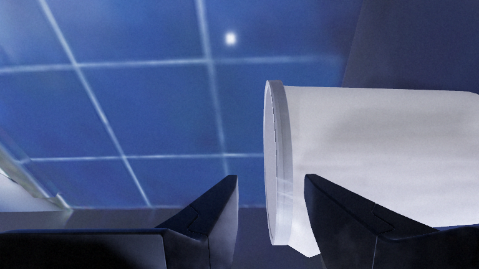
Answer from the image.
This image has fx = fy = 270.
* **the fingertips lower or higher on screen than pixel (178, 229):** Higher
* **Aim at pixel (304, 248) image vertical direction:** Down
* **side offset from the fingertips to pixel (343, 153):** Right 0.04 metres
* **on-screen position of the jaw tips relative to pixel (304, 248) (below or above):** Above
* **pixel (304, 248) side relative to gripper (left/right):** Right
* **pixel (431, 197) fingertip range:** 0.10 metres
